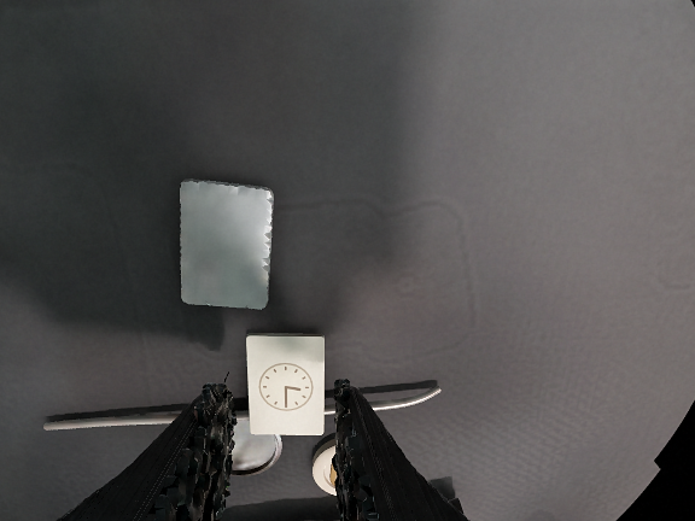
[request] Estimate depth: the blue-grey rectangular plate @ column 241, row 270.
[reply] It's 111 millimetres away.
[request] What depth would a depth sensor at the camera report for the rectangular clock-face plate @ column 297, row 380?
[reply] Looks like 124 millimetres.
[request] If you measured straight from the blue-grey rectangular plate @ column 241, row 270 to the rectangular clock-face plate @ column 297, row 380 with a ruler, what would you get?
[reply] It's about 32 millimetres.
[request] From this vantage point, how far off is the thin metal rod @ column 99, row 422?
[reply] Close to 128 millimetres.
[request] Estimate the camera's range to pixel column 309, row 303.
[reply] It's roughly 119 millimetres from the lens.
